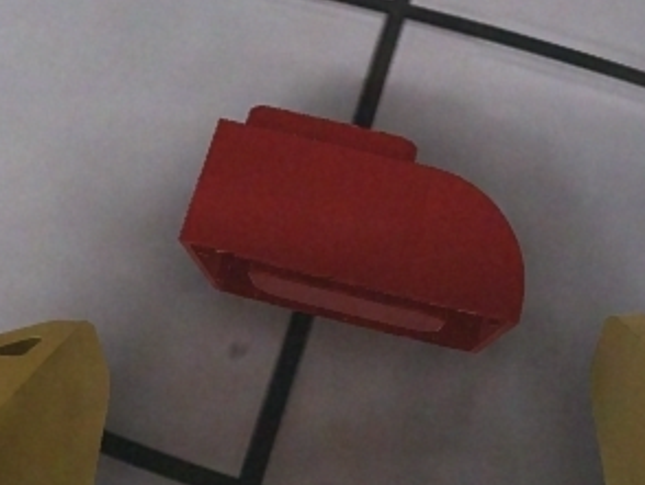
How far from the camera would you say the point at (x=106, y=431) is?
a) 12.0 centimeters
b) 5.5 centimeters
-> a)
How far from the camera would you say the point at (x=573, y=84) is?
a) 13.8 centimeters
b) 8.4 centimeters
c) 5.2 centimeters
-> a)
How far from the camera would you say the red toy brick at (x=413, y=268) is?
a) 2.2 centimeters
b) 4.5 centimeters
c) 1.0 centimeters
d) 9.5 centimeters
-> d)
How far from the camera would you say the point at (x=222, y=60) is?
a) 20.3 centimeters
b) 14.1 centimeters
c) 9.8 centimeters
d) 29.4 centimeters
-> b)
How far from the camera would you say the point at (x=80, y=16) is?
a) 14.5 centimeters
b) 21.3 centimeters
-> a)
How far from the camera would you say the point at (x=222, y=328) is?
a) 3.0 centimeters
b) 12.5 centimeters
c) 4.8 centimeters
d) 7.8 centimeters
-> b)
